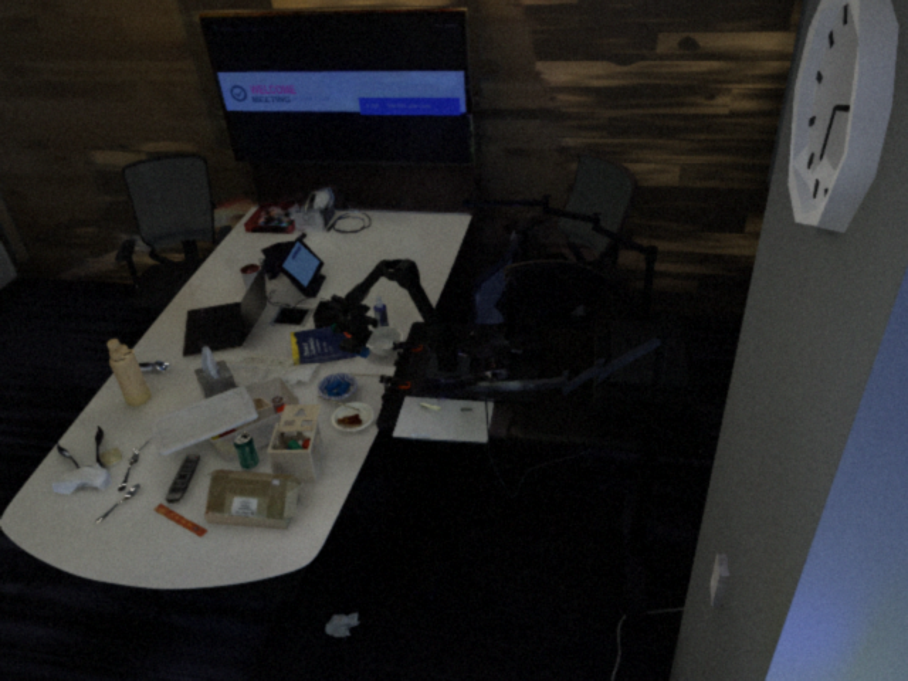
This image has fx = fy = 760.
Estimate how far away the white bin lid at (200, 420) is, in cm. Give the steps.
True size ~ 33.8 cm
Endpoints: (153, 439), (252, 401)
Apparent size = sqrt((252 - 153)**2 + (439 - 401)**2) = 106 px
Distance = focal length * true size / apparent size = 760 * 33.8 / 106 = 242.3 cm
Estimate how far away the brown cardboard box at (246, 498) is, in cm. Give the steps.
True size ~ 28.4 cm
Endpoints: (207, 496), (297, 502)
Apparent size = sqrt((297 - 207)**2 + (502 - 496)**2) = 90 px
Distance = focal length * true size / apparent size = 760 * 28.4 / 90 = 239.8 cm
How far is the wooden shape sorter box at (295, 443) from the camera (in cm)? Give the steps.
True size ~ 16.9 cm
Endpoints: (269, 443), (322, 443)
Apparent size = 322 - 269 = 53 px
Distance = focal length * true size / apparent size = 760 * 16.9 / 53 = 242.3 cm
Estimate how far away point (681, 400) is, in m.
2.348
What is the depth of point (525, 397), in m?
2.509
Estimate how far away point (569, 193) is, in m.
4.090
